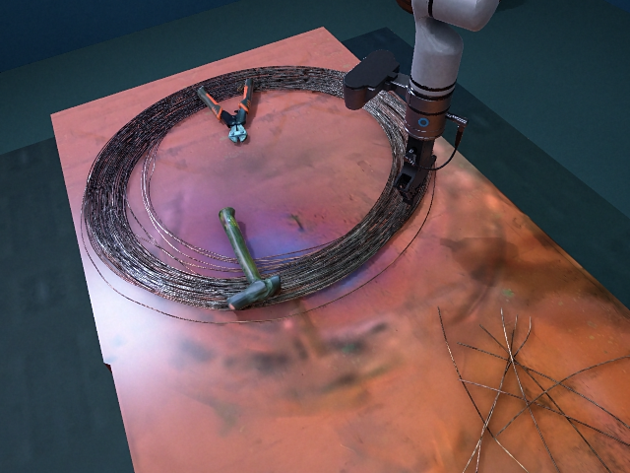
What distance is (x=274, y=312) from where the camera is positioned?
2.695 ft

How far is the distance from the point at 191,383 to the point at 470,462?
374 mm

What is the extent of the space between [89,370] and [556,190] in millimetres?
1678

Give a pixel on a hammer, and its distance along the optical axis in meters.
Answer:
(235, 236), 0.895 meters

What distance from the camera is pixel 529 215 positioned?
1.904 metres

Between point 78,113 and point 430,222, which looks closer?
point 430,222

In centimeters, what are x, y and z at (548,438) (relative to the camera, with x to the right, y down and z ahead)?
(28.0, 24.1, 65.8)

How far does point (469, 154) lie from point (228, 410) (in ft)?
5.540

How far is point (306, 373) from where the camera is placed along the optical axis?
748 mm

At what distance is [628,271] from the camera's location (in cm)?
170.6

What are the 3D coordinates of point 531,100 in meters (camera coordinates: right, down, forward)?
(0.921, -0.581, 2.345)

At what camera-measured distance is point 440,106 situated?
27.42 inches

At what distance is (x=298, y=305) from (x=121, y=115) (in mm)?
679

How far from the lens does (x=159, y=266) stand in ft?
2.953

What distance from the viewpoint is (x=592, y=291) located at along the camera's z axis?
0.790 meters

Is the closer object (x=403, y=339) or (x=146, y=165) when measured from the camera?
(x=403, y=339)

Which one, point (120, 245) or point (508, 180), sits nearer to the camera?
point (120, 245)

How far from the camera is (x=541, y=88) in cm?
239.4
